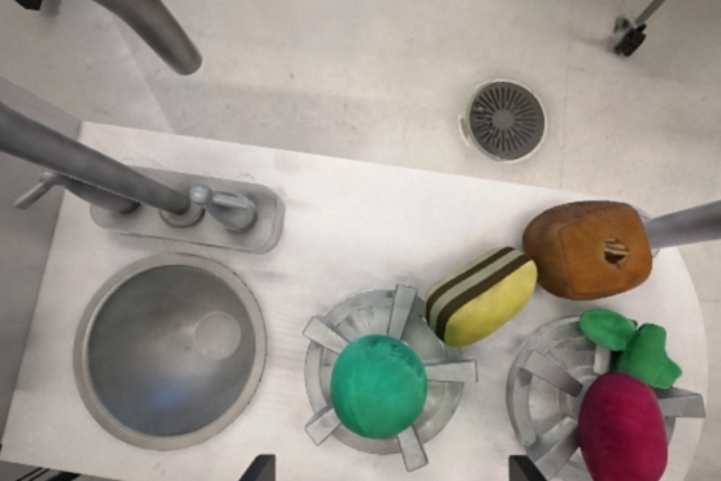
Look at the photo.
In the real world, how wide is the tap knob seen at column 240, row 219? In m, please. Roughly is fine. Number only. 0.02
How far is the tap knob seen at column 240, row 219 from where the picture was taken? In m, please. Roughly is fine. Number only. 0.20
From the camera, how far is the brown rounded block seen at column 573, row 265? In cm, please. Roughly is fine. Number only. 17
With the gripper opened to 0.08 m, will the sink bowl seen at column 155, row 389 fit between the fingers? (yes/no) no
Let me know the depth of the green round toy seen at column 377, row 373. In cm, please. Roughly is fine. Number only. 15
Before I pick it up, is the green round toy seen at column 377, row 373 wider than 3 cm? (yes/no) yes
